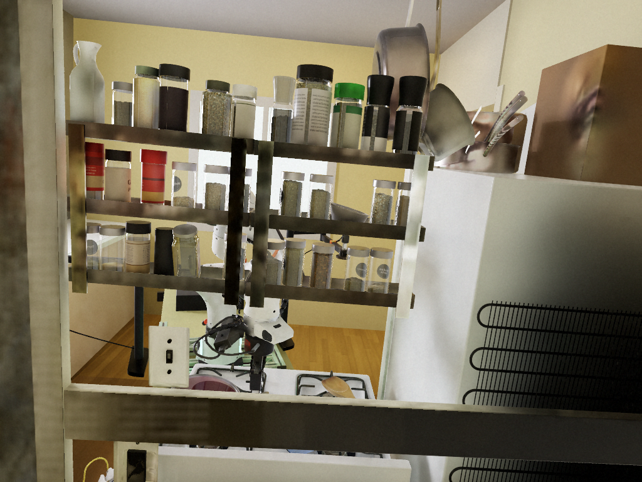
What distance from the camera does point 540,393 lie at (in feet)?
2.836

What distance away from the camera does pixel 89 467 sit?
215.9 centimetres

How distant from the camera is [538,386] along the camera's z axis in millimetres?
872

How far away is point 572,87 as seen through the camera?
44.41 inches

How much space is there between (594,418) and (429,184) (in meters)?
0.669

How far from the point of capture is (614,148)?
1.054 metres

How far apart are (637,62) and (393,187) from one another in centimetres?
76.6

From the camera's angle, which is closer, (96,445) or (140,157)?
(140,157)

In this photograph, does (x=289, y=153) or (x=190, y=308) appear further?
(x=190, y=308)

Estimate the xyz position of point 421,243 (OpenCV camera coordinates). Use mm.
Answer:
(296, 8, 1228)

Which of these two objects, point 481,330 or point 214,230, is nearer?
point 481,330

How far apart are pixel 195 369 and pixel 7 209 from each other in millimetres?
889

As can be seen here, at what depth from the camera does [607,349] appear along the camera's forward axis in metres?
0.846

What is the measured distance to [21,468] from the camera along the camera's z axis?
0.745 m

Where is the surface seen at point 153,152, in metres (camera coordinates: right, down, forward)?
(-0.289, -0.153, 0.719)

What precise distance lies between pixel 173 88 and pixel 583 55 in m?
1.037

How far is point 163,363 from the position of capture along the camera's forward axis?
0.772 meters
